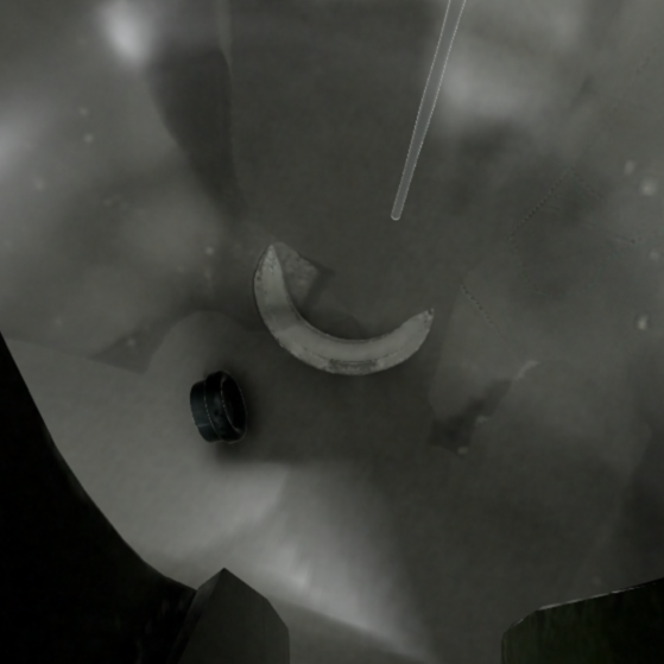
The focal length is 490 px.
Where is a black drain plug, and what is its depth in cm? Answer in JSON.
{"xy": [219, 419], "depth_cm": 16.4}
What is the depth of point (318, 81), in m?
0.198
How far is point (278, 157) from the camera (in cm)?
20.2
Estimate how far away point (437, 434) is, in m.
0.190
